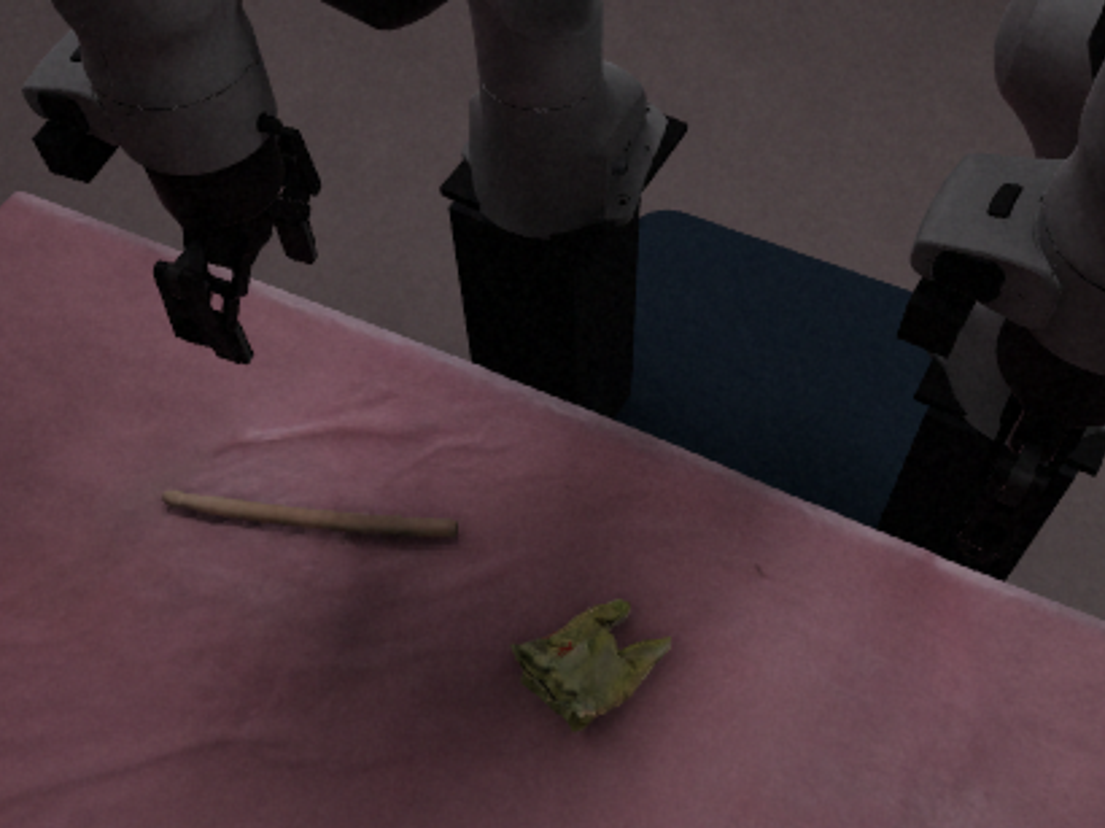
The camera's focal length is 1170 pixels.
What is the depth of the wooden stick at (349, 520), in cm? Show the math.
Actual span ~ 24.3 cm
Opposite edges: (161, 501), (458, 531)
Apparent span = sqrt((458 - 161)**2 + (531 - 501)**2) = 299 px
Distance from the camera = focal length * actual span / apparent span = 1170 * 24.3 / 299 = 95.1 cm
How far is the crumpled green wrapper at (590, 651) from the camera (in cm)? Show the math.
Actual span ~ 7.5 cm
Opposite edges: (570, 620), (622, 700)
Apparent span = sqrt((622 - 570)**2 + (700 - 620)**2) = 95 px
Distance from the camera = focal length * actual span / apparent span = 1170 * 7.5 / 95 = 92.4 cm
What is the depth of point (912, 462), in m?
1.111
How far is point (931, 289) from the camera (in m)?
0.517
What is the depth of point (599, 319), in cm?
126.5
